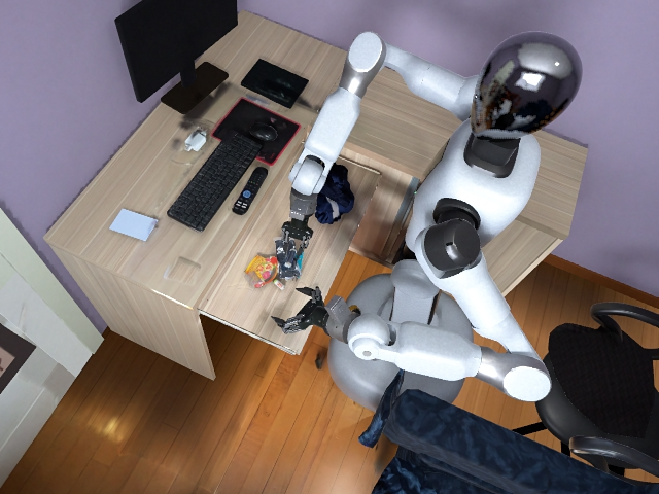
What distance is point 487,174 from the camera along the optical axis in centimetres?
108.8

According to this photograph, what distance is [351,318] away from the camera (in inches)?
46.45

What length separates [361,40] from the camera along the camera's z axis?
1.286m

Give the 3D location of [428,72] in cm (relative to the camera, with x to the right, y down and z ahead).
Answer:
(24.8, -43.5, 128.5)

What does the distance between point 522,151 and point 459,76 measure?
0.284m

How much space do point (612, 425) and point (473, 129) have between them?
1.316 m

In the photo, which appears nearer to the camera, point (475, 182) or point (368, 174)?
point (475, 182)

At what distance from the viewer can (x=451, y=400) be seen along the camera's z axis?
6.526 feet

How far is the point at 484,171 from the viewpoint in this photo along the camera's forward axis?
1087 mm

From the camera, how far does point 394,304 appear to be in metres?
1.656

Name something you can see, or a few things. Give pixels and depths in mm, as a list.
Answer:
- black notebook (280,91): 1858 mm
- flower basket card (270,262): 1614 mm
- white charger plug (196,140): 1691 mm
- pale flat rectangle (140,225): 1535 mm
- black keyboard (206,197): 1598 mm
- remote control (245,195): 1620 mm

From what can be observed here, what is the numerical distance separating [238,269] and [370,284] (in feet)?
2.359

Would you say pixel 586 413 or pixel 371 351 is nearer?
pixel 371 351

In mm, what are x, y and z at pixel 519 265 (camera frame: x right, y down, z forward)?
(722, 68, 1959)

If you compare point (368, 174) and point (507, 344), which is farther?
point (368, 174)

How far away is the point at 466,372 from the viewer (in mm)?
1117

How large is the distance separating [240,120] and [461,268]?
1043 millimetres

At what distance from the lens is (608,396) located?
1.825 metres
